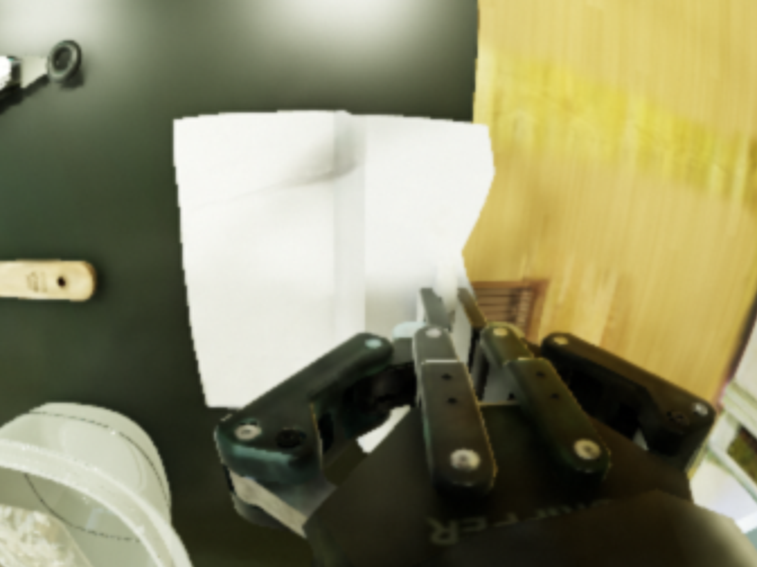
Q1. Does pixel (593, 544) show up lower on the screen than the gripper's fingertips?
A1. Yes.

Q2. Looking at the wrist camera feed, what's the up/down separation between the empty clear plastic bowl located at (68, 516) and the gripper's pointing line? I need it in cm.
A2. About 18.3 centimeters down.

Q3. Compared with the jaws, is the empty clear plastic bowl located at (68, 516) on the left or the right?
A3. Hmm, left.

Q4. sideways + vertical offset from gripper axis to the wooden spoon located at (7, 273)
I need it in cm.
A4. Move the gripper 24.2 centimeters left and 1.4 centimeters up.

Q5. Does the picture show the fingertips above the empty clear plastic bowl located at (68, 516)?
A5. Yes.

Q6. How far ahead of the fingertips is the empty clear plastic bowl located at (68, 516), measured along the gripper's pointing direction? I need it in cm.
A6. Looks like 1.0 centimeters.

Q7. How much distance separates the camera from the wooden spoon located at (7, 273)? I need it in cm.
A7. Roughly 18.9 centimeters from the viewpoint.

